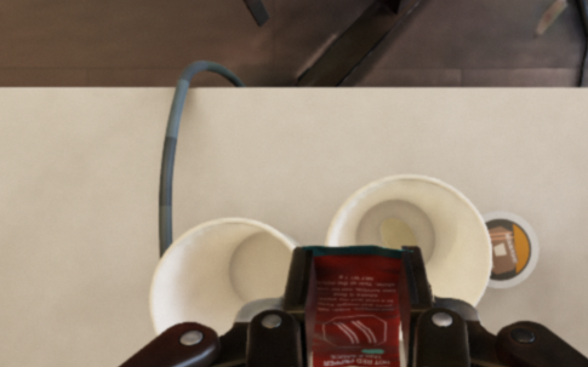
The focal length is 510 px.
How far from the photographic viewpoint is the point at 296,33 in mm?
1267

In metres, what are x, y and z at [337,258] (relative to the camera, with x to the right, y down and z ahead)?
(0.014, 0.024, 0.165)

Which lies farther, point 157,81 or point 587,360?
point 157,81

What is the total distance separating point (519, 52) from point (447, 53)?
0.17 meters

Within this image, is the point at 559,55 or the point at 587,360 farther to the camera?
the point at 559,55

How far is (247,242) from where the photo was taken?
1.267ft

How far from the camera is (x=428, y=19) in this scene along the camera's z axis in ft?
4.01

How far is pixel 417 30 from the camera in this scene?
1.23m

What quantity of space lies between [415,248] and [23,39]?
1.44m

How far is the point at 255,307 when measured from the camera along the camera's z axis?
14.1cm

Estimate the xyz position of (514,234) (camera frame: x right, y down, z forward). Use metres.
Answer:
(0.145, 0.034, 0.323)

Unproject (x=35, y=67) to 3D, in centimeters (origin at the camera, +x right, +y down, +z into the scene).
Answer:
(-62.7, -28.5, 135.4)

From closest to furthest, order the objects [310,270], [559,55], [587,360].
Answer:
[587,360] < [310,270] < [559,55]

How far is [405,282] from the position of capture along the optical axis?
0.14m

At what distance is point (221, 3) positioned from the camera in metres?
1.29

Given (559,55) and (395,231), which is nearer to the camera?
(395,231)

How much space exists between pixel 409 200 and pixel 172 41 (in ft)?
3.54

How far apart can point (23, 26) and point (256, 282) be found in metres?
1.25

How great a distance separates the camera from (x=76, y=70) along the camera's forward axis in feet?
4.39

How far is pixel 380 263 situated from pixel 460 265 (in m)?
0.16

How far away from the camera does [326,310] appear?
0.18 meters

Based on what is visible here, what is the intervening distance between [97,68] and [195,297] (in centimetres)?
114.0

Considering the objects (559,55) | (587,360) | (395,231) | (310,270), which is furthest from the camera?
(559,55)
